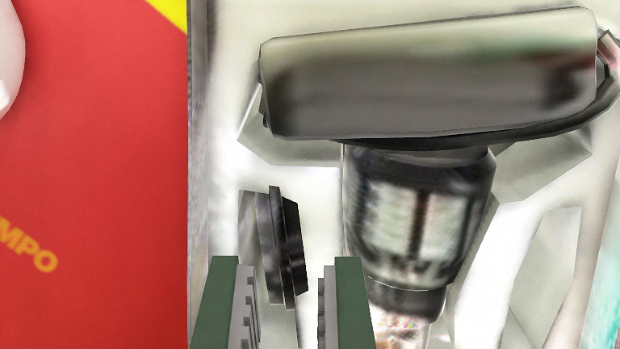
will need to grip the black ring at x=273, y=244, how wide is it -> 1 cm
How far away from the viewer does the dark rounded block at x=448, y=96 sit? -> 13 cm
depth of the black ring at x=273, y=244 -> 14 cm
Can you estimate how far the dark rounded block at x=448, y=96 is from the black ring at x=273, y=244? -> 5 cm
